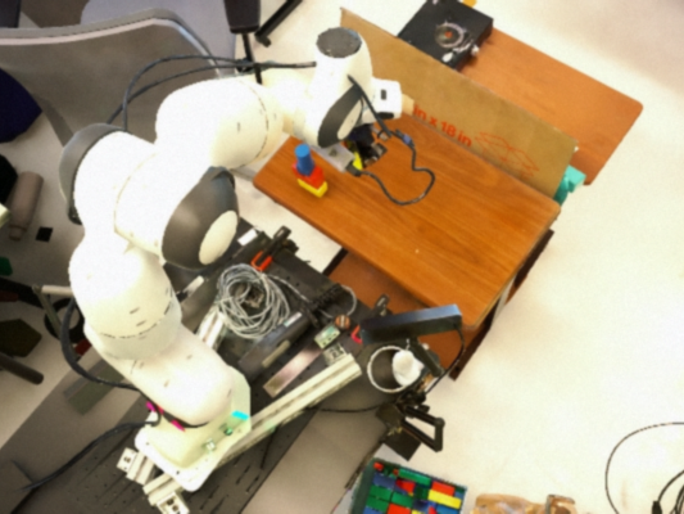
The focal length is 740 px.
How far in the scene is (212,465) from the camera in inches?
53.64

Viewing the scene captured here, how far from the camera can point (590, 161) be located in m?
1.762

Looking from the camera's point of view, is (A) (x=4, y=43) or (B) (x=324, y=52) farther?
(A) (x=4, y=43)

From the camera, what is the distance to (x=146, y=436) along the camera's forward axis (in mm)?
1375

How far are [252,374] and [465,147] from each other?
2.305 feet

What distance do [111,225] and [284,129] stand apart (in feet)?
1.338

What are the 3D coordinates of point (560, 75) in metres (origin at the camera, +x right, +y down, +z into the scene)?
(0.553, -0.460, 1.863)

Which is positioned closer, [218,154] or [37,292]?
[218,154]

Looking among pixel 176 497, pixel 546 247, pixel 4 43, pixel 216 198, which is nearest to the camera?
pixel 216 198

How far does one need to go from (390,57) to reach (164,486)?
1011 mm

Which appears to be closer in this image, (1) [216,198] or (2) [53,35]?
(1) [216,198]

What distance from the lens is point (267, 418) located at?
1.403m

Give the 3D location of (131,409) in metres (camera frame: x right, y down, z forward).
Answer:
(-0.416, 0.301, 1.463)

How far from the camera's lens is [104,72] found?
1614 millimetres

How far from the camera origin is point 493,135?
1.597 m

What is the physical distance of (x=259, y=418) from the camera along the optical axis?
139.2 centimetres

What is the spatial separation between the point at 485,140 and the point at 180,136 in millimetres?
944

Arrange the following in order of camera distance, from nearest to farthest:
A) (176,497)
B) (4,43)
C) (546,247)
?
1. (176,497)
2. (4,43)
3. (546,247)

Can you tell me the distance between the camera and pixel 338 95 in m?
1.117

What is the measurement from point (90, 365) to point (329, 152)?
0.691m

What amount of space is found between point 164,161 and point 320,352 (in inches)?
28.81

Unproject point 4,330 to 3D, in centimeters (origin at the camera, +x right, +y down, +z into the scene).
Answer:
(-106.2, 23.2, 233.0)

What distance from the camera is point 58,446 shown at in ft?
4.785
